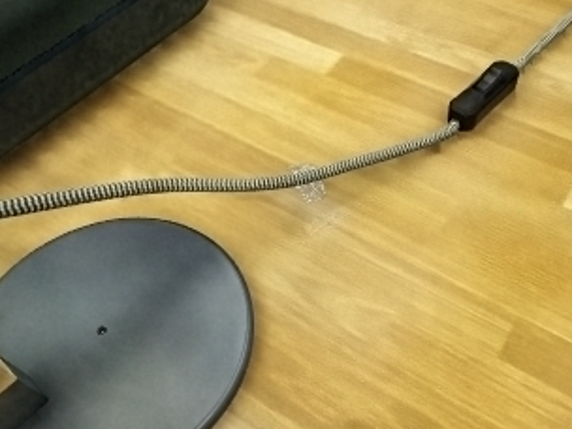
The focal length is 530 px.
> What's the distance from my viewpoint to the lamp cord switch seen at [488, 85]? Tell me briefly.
Approximately 13.3 inches.
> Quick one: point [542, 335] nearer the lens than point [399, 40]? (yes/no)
yes
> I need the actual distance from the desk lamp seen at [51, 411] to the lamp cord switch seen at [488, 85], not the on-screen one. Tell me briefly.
It's about 12.1 inches.
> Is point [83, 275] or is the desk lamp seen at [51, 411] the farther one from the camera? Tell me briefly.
It's point [83, 275].
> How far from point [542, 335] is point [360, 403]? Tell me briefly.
Close to 3.9 inches.
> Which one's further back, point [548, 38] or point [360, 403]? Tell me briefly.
Point [548, 38] is farther.
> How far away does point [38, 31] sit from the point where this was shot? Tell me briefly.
Roughly 13.7 inches from the viewpoint.
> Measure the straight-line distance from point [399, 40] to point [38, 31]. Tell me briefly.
Somewhere around 9.4 inches.
